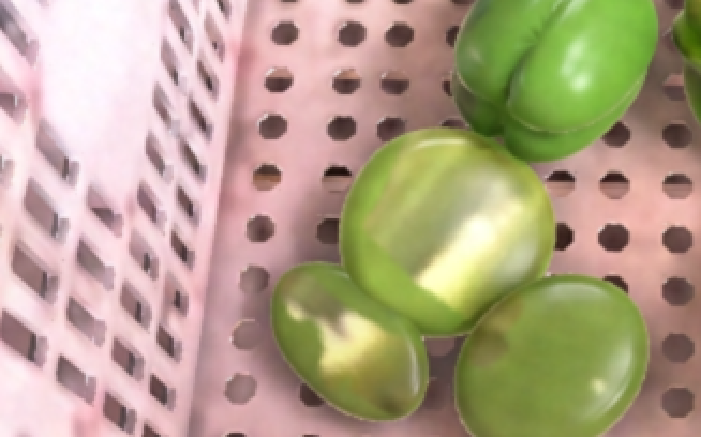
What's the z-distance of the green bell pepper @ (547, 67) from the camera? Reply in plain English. 17.7 inches or so.
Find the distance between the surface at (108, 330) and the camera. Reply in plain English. Looks like 16.1 inches.
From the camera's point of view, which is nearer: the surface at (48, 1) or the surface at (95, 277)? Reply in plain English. the surface at (48, 1)
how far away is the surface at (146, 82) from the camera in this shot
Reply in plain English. 17.1 inches.
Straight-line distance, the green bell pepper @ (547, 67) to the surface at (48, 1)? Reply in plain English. I'd say 6.6 inches.
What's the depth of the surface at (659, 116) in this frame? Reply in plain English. About 19.9 inches from the camera.
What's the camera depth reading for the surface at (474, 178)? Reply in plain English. It's about 18.7 inches away.
